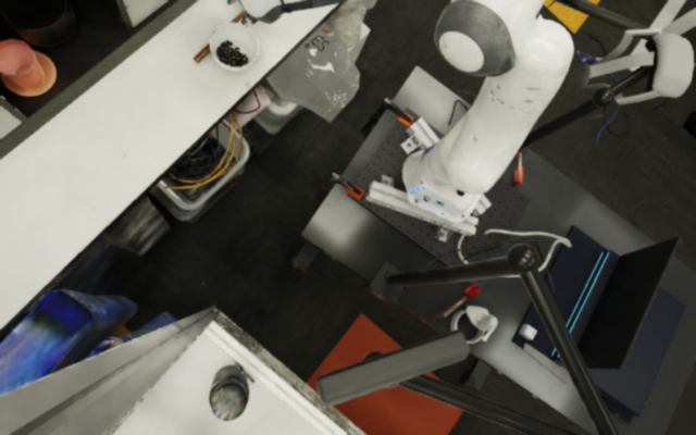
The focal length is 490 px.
(1) How far is the laptop @ [613, 342] from me, looking through this camera?
Solution: About 1.16 meters.
(2) depth check: the cables @ [208, 170] vs the white bowl @ [237, 35], which is farther
Solution: The cables.
(3) nearer the camera? the black flask @ [232, 394] or the spot at pixel [238, 212]
Solution: The black flask @ [232, 394].
(4) Identify the one closer to the camera: the spot at pixel [103, 81] or the spot at pixel [642, 246].
Solution: The spot at pixel [103, 81].
(5) Compute the depth of the grey container @ [170, 193] in camera coordinates.
Solution: About 1.35 meters.
